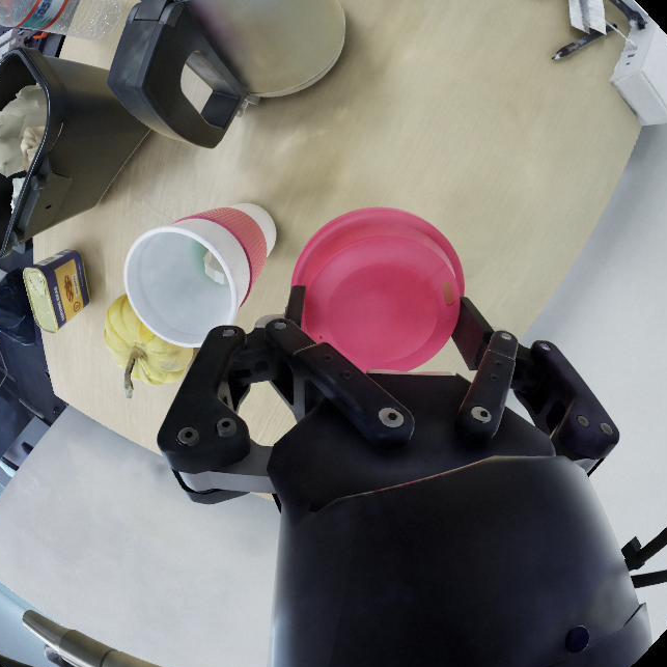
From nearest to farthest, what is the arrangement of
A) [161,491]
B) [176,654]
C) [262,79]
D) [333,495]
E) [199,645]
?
[333,495]
[262,79]
[176,654]
[199,645]
[161,491]

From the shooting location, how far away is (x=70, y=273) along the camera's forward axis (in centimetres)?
32.5

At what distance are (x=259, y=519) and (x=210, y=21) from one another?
2.840ft

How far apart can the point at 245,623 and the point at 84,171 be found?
31.99 inches

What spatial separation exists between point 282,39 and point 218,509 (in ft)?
2.744

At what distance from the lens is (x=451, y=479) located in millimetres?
40

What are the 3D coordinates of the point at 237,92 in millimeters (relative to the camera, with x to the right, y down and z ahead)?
(-76, -197, 197)

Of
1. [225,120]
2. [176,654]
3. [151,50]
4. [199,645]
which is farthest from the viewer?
[199,645]

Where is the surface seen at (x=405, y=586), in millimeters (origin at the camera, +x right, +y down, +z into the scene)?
(9, 31, 29)

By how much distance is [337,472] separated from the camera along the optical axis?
67 mm

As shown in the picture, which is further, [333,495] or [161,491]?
[161,491]

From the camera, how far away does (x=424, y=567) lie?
30 millimetres

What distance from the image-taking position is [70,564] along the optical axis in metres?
0.352

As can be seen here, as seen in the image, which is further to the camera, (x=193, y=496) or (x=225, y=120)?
(x=225, y=120)

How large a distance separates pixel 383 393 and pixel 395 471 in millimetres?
21

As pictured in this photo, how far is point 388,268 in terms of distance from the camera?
14.0 centimetres

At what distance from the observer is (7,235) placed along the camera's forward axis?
0.162 m

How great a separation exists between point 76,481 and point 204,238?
72.1 centimetres

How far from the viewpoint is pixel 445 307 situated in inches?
5.90

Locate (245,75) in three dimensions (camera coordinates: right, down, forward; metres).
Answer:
(-0.064, -0.196, 0.177)

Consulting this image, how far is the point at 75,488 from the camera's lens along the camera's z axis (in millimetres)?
483

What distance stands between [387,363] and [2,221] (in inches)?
16.00
